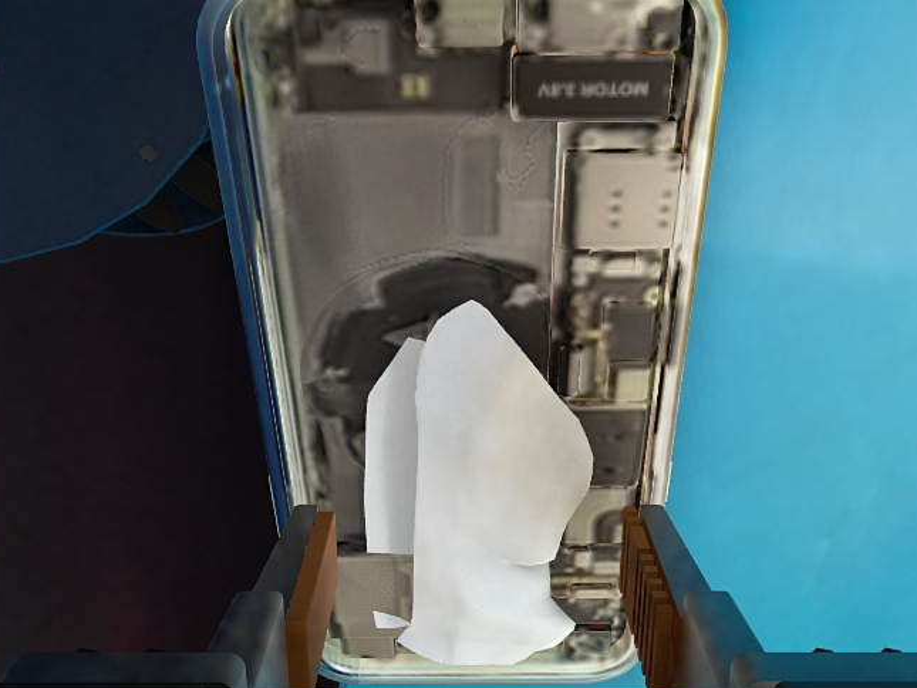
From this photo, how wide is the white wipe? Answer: 43 mm
